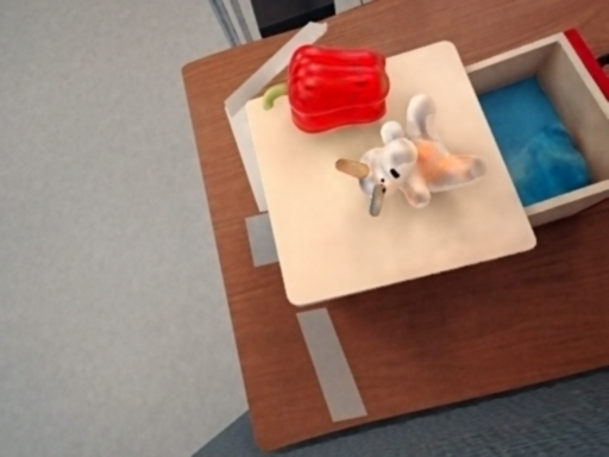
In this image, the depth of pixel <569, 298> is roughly 28 cm.
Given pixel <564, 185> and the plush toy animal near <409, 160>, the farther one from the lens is pixel <564, 185>.
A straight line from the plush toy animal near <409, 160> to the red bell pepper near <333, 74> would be 7 cm long.
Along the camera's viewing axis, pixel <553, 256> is 29 cm out.
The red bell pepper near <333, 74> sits 20 cm from the camera.
